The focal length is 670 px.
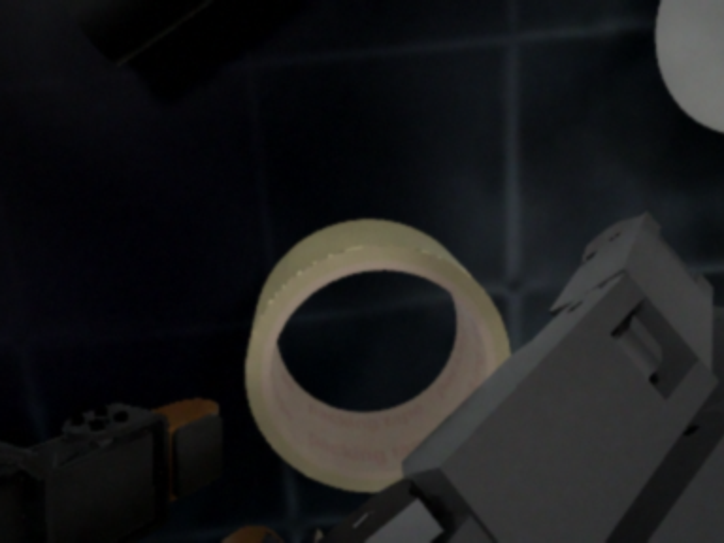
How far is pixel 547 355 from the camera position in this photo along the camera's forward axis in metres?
0.108

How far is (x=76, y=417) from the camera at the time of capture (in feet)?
0.620

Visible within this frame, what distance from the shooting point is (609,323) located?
4.53 inches

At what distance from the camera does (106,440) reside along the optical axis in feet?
0.608

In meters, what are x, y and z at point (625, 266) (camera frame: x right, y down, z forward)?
(0.050, -0.001, 0.128)

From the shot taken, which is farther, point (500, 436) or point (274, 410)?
point (274, 410)

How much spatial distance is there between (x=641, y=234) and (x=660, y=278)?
1.5cm

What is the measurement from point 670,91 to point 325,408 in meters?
0.189

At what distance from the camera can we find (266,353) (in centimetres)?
23.0

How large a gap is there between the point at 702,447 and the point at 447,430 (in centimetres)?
4.6

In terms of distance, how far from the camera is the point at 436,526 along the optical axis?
0.087 metres

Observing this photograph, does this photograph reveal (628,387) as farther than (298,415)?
No

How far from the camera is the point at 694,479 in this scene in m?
0.110

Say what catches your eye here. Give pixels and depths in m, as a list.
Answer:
- yellowish tape roll [336, 251]: 0.224 m

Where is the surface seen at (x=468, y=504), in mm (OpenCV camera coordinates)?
(15, 32, 93)

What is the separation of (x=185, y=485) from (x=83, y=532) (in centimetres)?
3.7

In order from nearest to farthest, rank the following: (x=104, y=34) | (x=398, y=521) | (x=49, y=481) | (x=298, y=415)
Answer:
(x=398, y=521) < (x=49, y=481) < (x=104, y=34) < (x=298, y=415)

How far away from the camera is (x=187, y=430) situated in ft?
0.678
